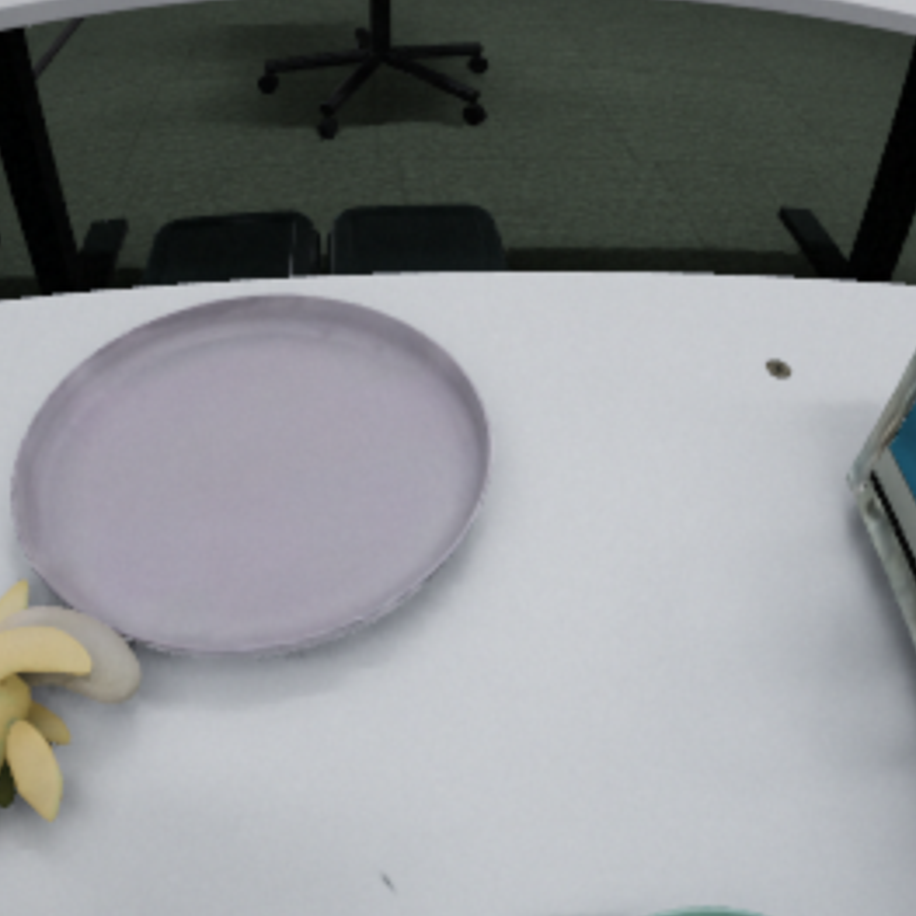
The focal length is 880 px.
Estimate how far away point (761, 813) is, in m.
0.35
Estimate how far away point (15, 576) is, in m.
0.44
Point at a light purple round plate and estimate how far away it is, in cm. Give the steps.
Position in the image: (203, 437)
Opposite edges: (13, 475), (491, 475)
Apparent size = 491 - 13 = 478 px
True size ≈ 27.0 cm
Distance = focal length × true size / apparent size = 880 × 27.0 / 478 = 49.7 cm
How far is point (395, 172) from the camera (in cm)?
187.2
